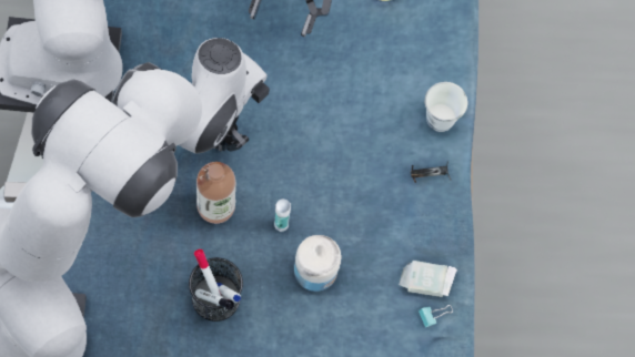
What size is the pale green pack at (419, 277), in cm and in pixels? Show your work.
Actual size ≈ 8.7 cm
Edge pixels: (401, 274), (451, 282)
Apparent size = √((451 − 401)² + (282 − 274)²) = 51 px
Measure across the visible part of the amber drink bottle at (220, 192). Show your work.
Actual size ≈ 6.4 cm
Edge pixels: (196, 192), (235, 192)
Apparent size = 235 − 196 = 39 px
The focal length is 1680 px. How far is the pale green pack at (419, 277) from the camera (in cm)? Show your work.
Depth = focal length × actual size / apparent size = 1680 × 8.7 / 51 = 286.6 cm
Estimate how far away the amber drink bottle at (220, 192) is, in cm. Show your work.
Depth = focal length × actual size / apparent size = 1680 × 6.4 / 39 = 275.7 cm
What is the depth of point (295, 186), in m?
2.966
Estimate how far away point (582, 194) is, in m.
3.772
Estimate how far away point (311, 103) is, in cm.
301.7
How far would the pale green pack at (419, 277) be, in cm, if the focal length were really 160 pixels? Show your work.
Depth = focal length × actual size / apparent size = 160 × 8.7 / 51 = 27.3 cm
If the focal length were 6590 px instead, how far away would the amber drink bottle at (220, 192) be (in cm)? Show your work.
Depth = focal length × actual size / apparent size = 6590 × 6.4 / 39 = 1081.4 cm
